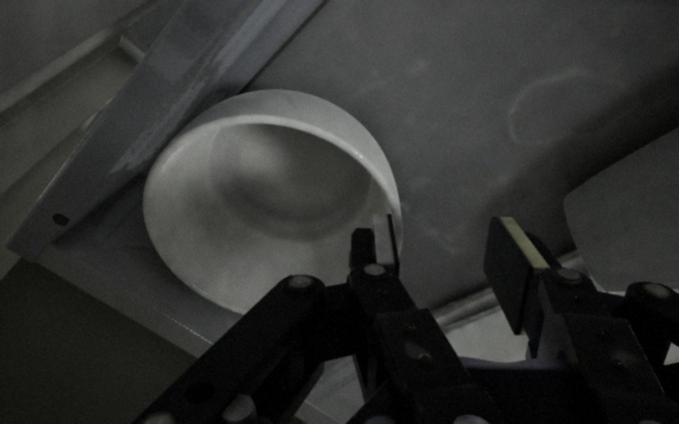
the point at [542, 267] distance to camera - 12.8 centimetres.
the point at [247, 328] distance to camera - 10.0 centimetres.
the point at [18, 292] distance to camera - 68.1 centimetres.
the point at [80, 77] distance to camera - 23.4 centimetres.
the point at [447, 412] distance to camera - 7.1 centimetres.
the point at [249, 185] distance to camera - 23.2 centimetres.
